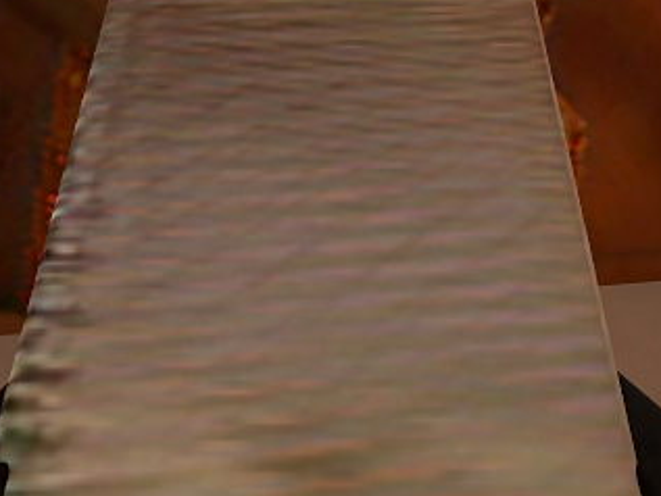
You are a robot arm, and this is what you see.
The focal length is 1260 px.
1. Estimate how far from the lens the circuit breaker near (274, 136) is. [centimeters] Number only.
9.0
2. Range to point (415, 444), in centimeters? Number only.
6.9
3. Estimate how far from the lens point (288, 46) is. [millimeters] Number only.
98
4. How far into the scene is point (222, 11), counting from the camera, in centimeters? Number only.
10.2
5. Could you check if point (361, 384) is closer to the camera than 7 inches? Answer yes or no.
Yes.
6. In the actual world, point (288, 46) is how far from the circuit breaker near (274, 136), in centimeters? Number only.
1.1
